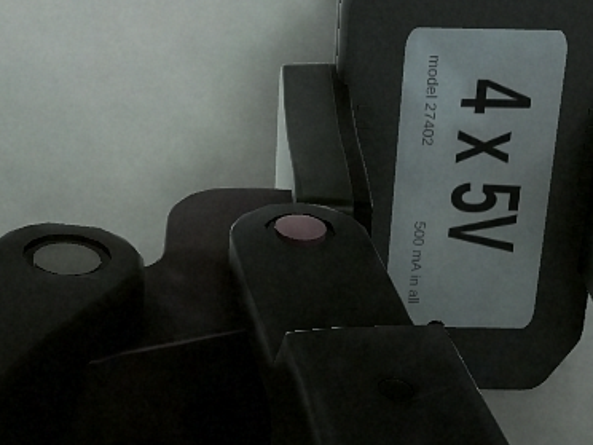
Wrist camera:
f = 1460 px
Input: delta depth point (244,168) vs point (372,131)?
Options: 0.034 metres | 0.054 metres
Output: 0.054 metres
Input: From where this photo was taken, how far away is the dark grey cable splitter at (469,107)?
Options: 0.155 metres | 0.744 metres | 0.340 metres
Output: 0.155 metres
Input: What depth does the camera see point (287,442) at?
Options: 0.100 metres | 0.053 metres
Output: 0.100 metres
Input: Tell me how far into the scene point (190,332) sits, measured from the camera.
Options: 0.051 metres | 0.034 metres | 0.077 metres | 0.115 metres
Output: 0.115 metres
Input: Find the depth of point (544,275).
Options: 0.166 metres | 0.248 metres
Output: 0.166 metres
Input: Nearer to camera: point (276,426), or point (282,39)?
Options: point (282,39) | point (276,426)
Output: point (276,426)
